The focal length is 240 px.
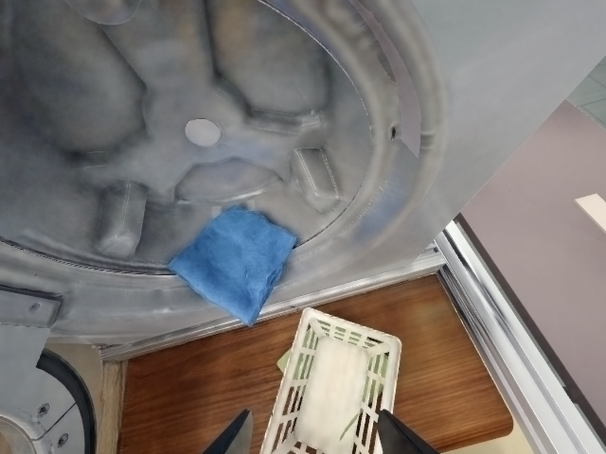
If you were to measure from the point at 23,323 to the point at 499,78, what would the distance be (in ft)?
0.93

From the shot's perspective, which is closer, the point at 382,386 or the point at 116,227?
the point at 116,227

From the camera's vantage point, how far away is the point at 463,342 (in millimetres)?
290

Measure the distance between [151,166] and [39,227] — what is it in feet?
0.28

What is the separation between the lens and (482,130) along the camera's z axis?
0.11m

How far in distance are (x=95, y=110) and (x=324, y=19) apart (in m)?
0.18

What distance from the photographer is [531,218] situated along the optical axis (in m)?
0.49

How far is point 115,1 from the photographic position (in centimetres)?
8.1

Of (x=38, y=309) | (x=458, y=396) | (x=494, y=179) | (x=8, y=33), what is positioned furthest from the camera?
(x=494, y=179)

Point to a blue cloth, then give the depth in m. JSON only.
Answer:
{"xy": [241, 248], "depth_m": 0.255}

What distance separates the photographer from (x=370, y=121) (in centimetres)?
12.8

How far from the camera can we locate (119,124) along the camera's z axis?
18.6 centimetres

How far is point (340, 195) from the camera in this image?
0.21 meters

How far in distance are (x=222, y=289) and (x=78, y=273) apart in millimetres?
109

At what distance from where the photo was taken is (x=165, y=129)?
181 mm

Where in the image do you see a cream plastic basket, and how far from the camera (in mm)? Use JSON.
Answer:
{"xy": [338, 393], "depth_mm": 273}

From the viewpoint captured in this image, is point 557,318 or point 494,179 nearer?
point 557,318

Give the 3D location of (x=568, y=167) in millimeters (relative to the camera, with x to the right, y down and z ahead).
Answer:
(590, -131, 531)

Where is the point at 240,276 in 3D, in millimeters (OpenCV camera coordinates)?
(-62, 50, 240)
